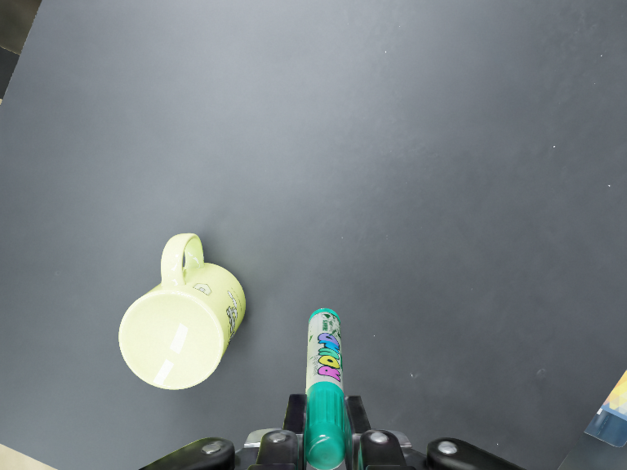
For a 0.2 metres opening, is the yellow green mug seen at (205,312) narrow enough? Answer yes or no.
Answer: Yes.
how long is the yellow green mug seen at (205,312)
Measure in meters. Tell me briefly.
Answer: It's 0.118 metres long.
